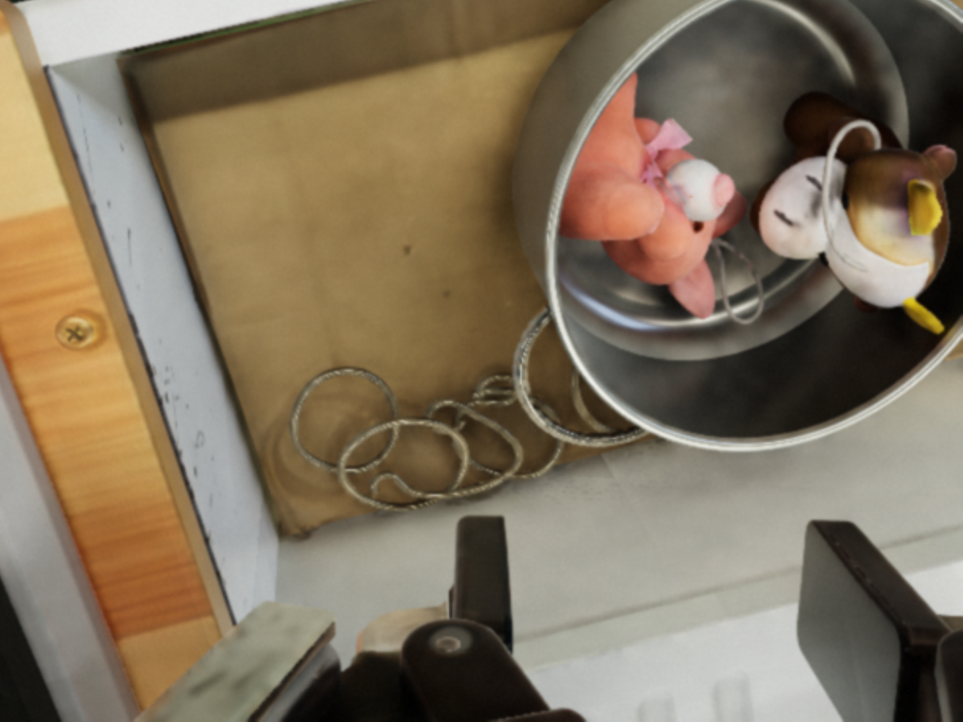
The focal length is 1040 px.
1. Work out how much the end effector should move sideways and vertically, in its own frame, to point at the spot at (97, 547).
Left: 105 millimetres / down: 17 millimetres
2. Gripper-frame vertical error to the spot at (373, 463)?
Down: 36 millimetres
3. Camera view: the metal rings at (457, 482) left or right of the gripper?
Left
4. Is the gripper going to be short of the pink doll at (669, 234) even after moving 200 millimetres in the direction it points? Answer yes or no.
No
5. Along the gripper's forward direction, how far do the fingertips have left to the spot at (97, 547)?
42 millimetres
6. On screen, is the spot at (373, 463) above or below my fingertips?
Above
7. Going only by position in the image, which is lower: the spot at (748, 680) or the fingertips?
The spot at (748, 680)
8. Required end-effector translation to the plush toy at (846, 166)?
Right: 67 millimetres / up: 55 millimetres / forward: 115 millimetres
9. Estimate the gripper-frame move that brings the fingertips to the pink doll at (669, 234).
Right: 19 millimetres / up: 39 millimetres / forward: 99 millimetres
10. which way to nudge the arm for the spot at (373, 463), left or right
Left
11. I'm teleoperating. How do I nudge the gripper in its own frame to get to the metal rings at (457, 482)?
Left: 33 millimetres / down: 44 millimetres / forward: 148 millimetres
